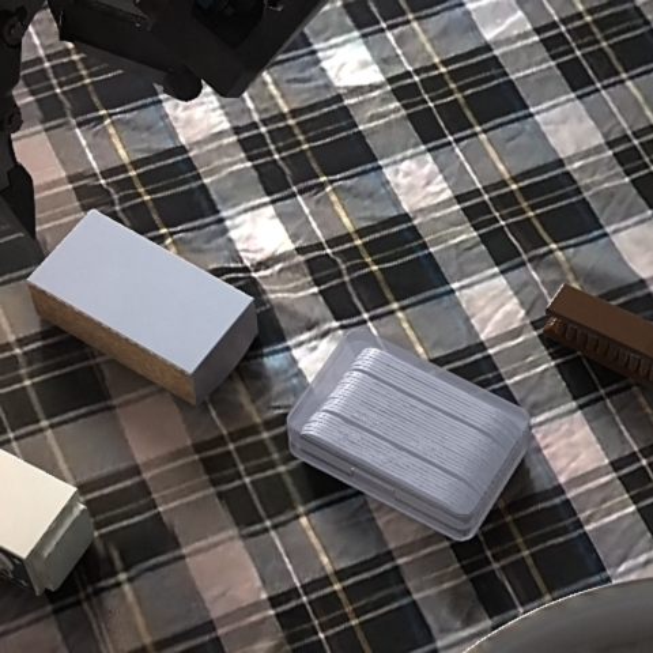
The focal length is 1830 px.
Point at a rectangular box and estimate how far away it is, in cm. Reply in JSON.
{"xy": [106, 295], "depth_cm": 68.4}
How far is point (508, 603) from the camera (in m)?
0.655
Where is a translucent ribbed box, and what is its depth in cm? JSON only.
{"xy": [427, 422], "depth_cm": 66.8}
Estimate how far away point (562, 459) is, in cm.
68.8
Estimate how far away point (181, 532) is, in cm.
66.2
